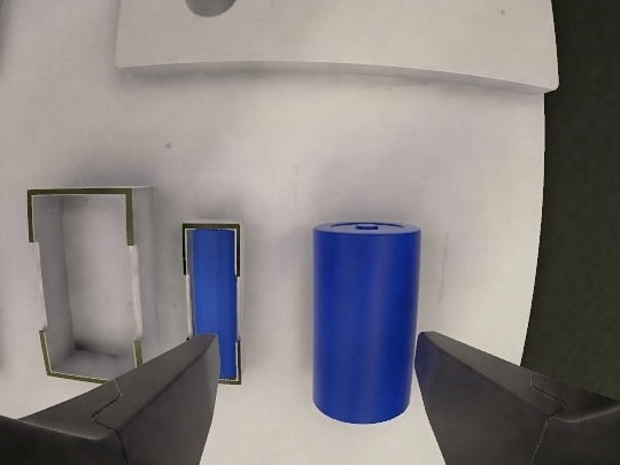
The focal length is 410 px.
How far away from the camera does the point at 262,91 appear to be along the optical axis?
0.430ft

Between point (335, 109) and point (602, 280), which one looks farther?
point (602, 280)

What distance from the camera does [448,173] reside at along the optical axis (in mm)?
138

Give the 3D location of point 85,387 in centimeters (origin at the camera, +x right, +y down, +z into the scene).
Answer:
(-9.0, 6.3, 14.2)

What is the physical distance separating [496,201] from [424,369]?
0.076 metres

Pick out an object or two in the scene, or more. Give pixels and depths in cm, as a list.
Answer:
- large blue cylinder [369, 261]: 10.7 cm
- thin blue cylinder [221, 248]: 12.3 cm

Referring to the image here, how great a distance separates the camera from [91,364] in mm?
130

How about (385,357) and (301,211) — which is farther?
(301,211)

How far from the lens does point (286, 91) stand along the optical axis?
0.131 meters

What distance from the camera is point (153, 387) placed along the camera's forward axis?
0.061 m

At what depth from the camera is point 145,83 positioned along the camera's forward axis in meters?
0.128

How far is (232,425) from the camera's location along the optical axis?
0.147m

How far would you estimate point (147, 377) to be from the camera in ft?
0.213

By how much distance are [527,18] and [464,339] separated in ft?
0.392

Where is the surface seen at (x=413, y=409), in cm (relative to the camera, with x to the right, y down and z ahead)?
(4.1, 6.9, 14.9)

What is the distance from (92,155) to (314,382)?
0.356 feet

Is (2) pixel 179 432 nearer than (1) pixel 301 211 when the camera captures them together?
Yes
